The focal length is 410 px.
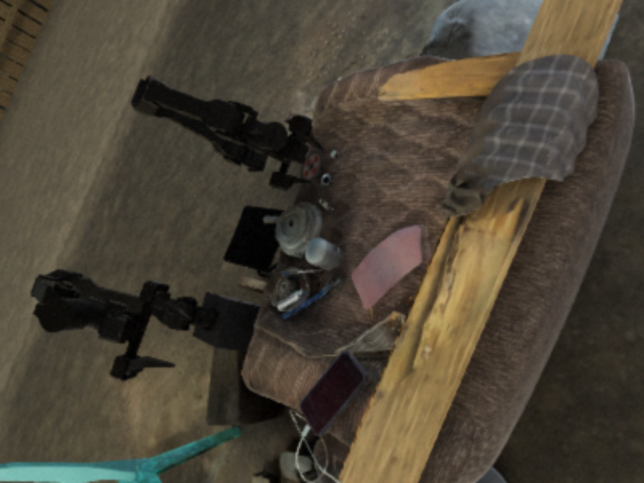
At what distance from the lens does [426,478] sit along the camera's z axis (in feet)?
2.043

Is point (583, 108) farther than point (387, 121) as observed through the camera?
No

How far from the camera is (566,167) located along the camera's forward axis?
24.14 inches

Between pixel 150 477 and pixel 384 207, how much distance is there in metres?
1.038

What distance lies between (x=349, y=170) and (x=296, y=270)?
0.279 meters

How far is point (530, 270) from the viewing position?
64.6 cm

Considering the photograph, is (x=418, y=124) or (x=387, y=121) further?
(x=387, y=121)

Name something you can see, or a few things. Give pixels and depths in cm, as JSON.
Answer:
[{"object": "pink sheet", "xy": [403, 251], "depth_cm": 82.2}, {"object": "short pale plank", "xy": [469, 89], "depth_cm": 75.9}, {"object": "grey rag", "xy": [542, 95], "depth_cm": 61.3}]

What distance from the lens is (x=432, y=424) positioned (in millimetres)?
595

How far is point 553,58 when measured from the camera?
0.617 meters

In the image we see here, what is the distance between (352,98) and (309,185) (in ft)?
0.802

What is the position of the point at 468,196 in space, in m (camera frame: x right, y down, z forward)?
(0.233, -0.071, 0.639)

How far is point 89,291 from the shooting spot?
3.379 ft

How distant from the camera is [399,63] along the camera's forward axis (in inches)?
38.35

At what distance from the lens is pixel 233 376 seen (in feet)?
4.574

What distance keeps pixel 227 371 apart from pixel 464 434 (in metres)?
0.976

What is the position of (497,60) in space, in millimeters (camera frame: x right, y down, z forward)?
(320, -330, 734)

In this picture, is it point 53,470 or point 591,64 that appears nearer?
point 591,64
